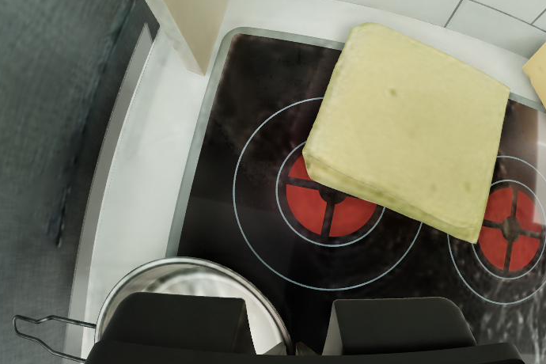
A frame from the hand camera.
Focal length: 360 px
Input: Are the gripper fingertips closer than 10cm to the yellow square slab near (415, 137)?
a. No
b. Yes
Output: a.
